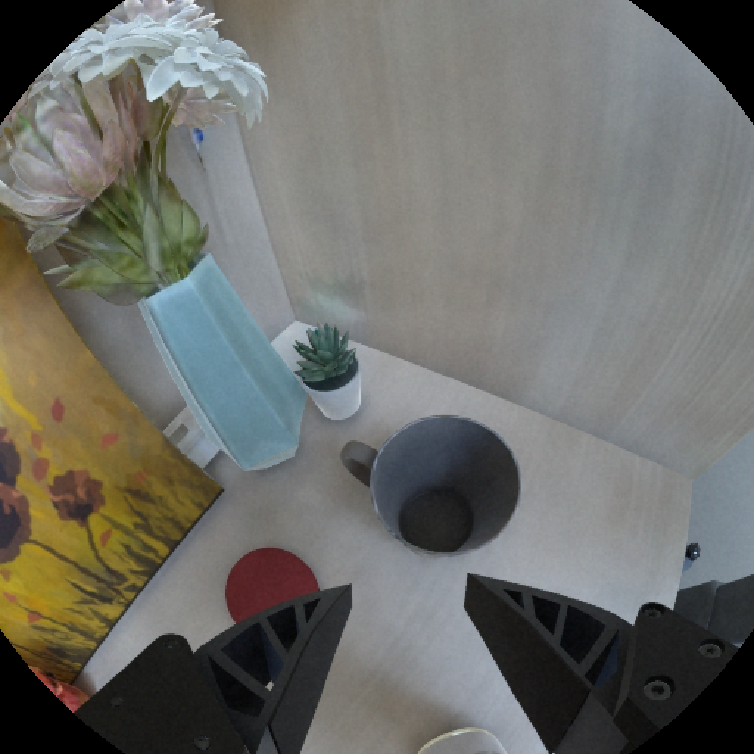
Input: In the tool frame, what's the up-or-down component of the offset to the small potted succulent near (x=337, y=383) from the tool axis in cm?
Output: Up: 9.2cm
Input: the light blue vase near (x=199, y=352) less than 40cm from the end effector fingertips
Write 1 for yes and 0 for no.
Output: 1
Input: Please give the three-axis offset from the jaws to the grey mug near (x=442, y=482). I need it in cm.
Output: Right: 4.4cm / up: 0.6cm / forward: 16.0cm
Input: Ignoring left-right and up-down, how far ahead of the fingers along the gripper's axis is the small potted succulent near (x=337, y=383) in cm?
Output: About 18.2cm
